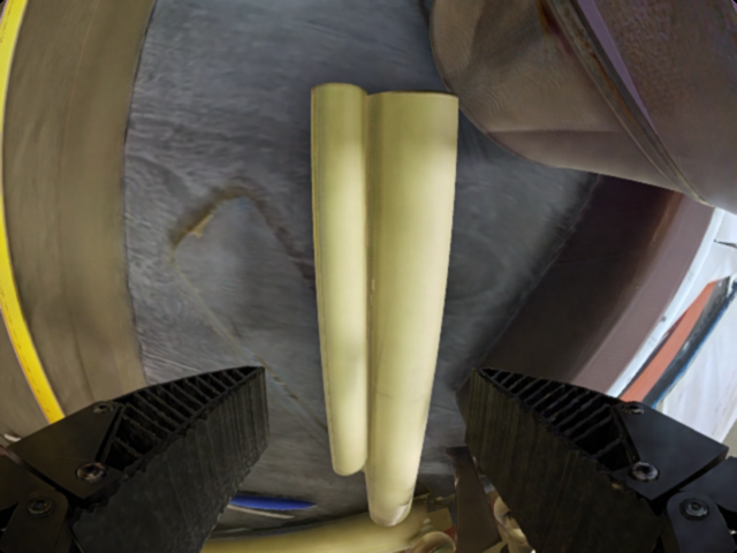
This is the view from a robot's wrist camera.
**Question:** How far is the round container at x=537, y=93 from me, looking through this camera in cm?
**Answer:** 5.6

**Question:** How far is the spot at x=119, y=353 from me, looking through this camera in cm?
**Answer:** 12.9

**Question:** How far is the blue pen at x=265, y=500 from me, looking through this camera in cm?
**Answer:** 17.1

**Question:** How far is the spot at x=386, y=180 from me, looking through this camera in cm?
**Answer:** 8.8

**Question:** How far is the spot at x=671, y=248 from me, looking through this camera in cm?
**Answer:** 8.1

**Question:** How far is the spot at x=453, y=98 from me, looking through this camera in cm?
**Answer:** 8.0

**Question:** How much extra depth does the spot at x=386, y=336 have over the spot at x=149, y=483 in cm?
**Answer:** 7.3

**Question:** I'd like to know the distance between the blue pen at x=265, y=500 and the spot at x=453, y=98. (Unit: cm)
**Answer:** 24.5

